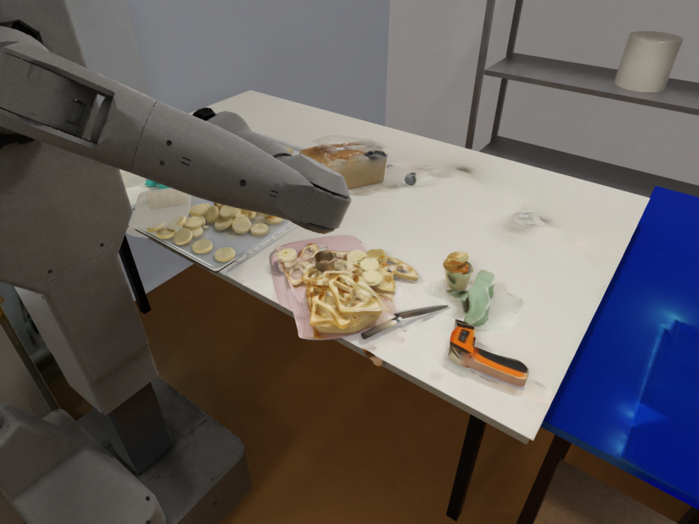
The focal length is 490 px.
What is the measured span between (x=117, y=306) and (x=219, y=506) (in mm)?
715

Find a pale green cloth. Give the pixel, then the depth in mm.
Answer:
[484, 283], 1144 mm

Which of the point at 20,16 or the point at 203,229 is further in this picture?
the point at 203,229

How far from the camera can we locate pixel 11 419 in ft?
3.391

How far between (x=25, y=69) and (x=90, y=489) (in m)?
0.965

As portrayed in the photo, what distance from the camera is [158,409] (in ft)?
4.366

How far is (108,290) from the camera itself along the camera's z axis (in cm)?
102.7

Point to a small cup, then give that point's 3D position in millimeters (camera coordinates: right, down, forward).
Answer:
[452,266], at (247, 11, 1181)

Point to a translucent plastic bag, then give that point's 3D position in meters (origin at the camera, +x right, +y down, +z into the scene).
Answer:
(149, 202), at (-0.588, -0.175, 1.439)

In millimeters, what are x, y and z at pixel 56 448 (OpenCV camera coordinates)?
(-673, 428, 1125)

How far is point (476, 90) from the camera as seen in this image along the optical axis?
259.7 centimetres

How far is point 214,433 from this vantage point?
1.475 meters

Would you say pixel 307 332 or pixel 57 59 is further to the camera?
pixel 307 332

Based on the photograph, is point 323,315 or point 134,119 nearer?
point 134,119

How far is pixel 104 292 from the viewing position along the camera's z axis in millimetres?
1022

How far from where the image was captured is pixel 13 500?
108.3cm

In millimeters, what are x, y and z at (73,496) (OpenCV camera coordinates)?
(-638, 542, 1133)

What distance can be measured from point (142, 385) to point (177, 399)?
380mm

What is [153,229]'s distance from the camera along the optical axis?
1382 millimetres

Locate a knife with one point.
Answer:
(364,335)

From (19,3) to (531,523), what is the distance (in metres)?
1.702
